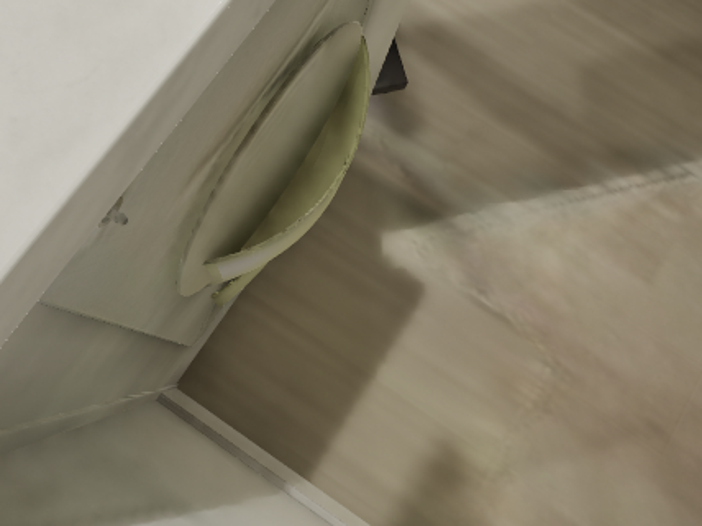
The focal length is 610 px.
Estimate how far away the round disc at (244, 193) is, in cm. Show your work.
Real span ~ 26.9 cm
Edges: (179, 292), (358, 23)
Span in the image = sqrt((358 - 179)**2 + (292 - 23)**2) = 323 px
Distance from the camera = focal length * real span / span in the image = 610 * 26.9 / 323 = 50.8 cm
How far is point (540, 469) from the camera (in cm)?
110.4
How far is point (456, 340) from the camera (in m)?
1.15
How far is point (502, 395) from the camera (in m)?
1.13
